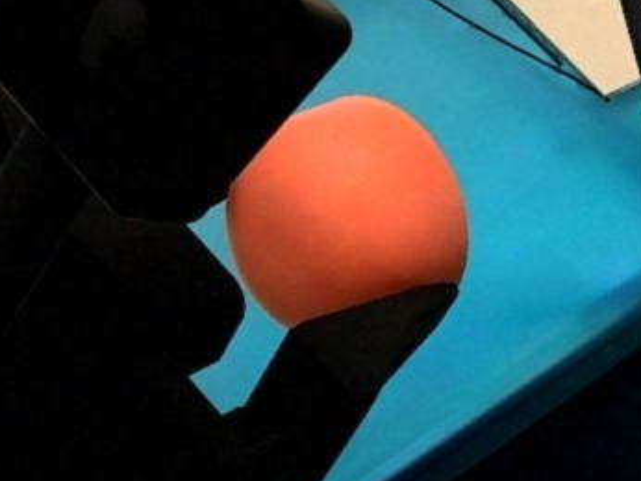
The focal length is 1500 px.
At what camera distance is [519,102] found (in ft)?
1.80

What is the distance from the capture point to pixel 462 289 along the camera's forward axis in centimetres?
49.8

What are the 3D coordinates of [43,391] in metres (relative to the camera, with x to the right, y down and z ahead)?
(-0.046, 0.025, 0.257)

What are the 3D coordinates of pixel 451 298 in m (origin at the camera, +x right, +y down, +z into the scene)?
(0.029, 0.013, 0.335)

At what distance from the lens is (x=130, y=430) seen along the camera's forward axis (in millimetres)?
265

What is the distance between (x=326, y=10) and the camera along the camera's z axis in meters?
0.22

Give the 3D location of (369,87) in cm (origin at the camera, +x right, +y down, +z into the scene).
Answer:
(1.8, -5.6, 55.3)

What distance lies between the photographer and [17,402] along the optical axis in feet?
0.83

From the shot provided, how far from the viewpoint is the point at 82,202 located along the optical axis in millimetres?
236

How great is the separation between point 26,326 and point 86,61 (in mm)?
58

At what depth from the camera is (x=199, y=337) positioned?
0.889 feet

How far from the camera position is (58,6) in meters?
0.22

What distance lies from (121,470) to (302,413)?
0.03 m

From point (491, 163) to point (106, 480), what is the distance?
0.28 m

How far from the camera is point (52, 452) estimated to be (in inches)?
10.19
